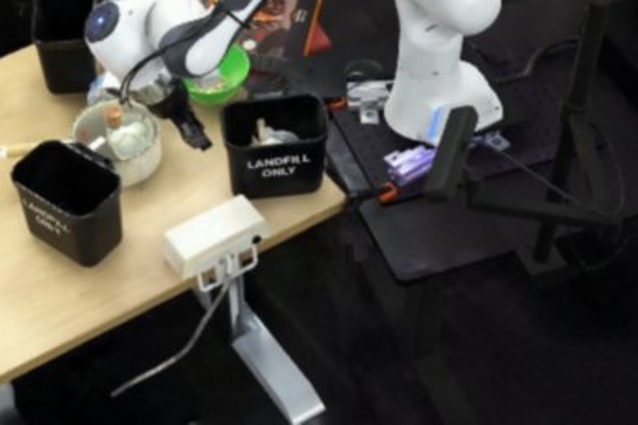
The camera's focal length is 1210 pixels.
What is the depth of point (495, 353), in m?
2.850
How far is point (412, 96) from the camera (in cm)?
224.5
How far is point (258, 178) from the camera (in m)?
2.197
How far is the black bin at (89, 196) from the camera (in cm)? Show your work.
Real size ≈ 23.1 cm
Edge pixels: (27, 153), (118, 244)
Apparent size = sqrt((118 - 27)^2 + (244 - 153)^2) = 129 px
Distance from the camera = focal length * real size / apparent size = 1210 * 23.1 / 129 = 216.7 cm
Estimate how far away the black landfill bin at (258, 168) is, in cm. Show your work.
Real size ≈ 19.6 cm
Edge pixels: (270, 92), (283, 197)
Apparent size = sqrt((283 - 270)^2 + (197 - 92)^2) = 106 px
Distance from the camera = focal length * real size / apparent size = 1210 * 19.6 / 106 = 223.7 cm
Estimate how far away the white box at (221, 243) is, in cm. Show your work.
Real size ≈ 18.8 cm
Edge pixels: (173, 268), (266, 221)
Apparent size = sqrt((266 - 173)^2 + (268 - 221)^2) = 104 px
Distance from the camera = focal length * real size / apparent size = 1210 * 18.8 / 104 = 218.7 cm
